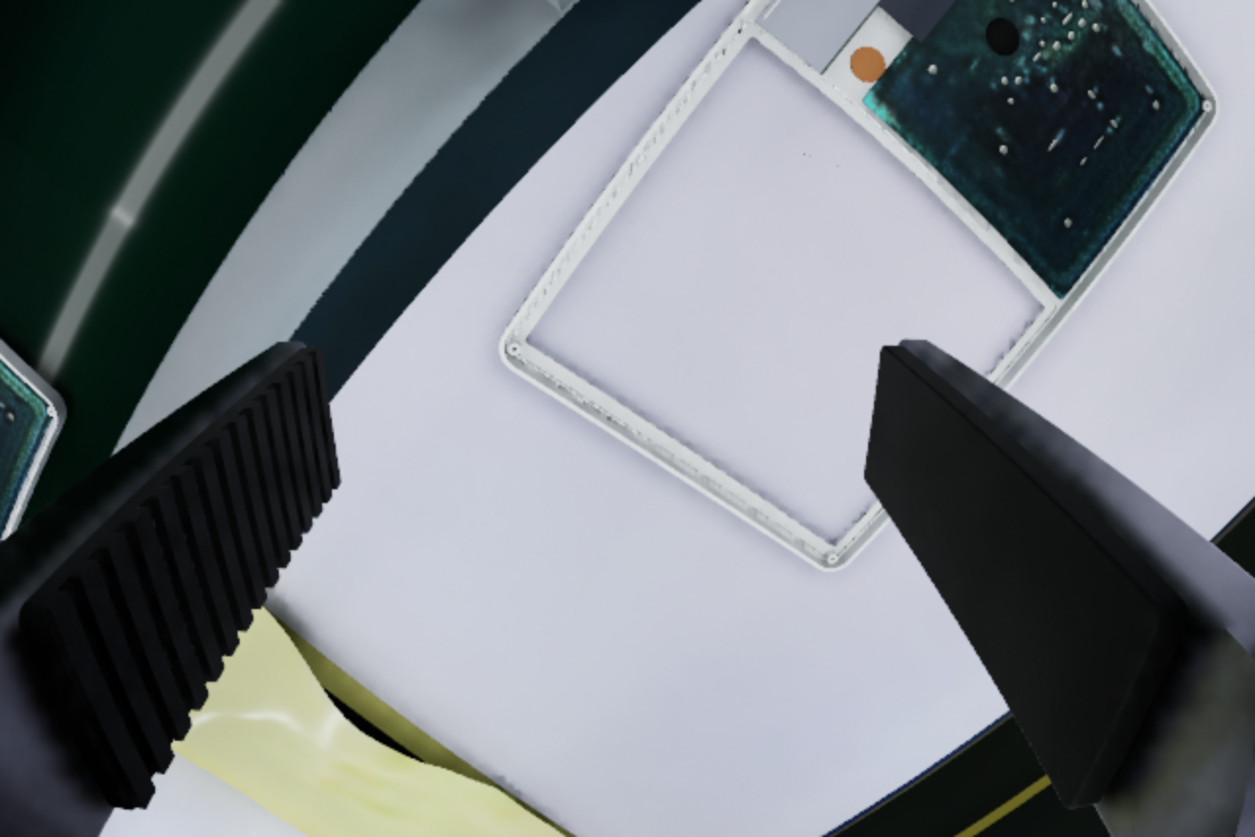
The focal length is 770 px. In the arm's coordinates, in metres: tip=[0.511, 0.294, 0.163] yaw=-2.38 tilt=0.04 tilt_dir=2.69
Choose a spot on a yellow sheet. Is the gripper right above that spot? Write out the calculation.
Yellow sheet: at (272, 700)
Spot straight below the gripper: (595, 222)
Error right in the picture ≈ -0.158 m
Error up in the picture ≈ -0.212 m
Picture right, in the arm's axes = (cos(yaw), sin(yaw)) = (cos(-2.38), sin(-2.38)) = (-0.724, -0.690)
Picture up, in the arm's axes = (-sin(yaw), cos(yaw)) = (0.690, -0.724)
Move = error right × picture right + error up × picture up = -0.158 × (-0.724, -0.690) + (-0.212) × (0.690, -0.724) = (-0.032, 0.263) m
Goal = tip + move = (0.511, 0.294) + (-0.032, 0.263) = (0.479, 0.557) m
Length of the move = √((-0.032)² + 0.263²) = 0.265 m
Lined up (within 0.02 m)? 0.265 ≥ 0.02, so no
